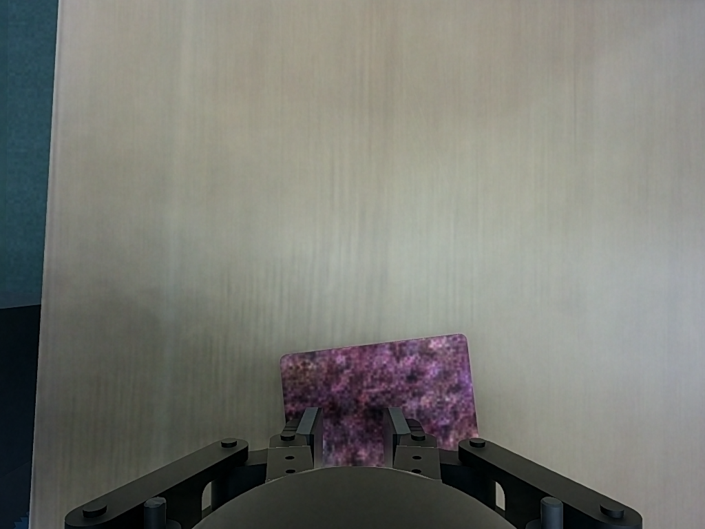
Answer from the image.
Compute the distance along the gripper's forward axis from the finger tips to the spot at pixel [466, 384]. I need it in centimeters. Close to 1.6 cm.
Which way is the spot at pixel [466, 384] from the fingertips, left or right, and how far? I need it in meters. Just about 0.050 m right.
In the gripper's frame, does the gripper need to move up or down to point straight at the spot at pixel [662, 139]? Move up.
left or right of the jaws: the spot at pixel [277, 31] Left, that's it.
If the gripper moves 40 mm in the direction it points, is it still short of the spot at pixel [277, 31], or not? No
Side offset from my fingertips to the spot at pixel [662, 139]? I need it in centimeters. Should be 13.9 cm right.
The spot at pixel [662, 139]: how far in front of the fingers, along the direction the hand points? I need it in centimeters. Around 1.5 cm forward.
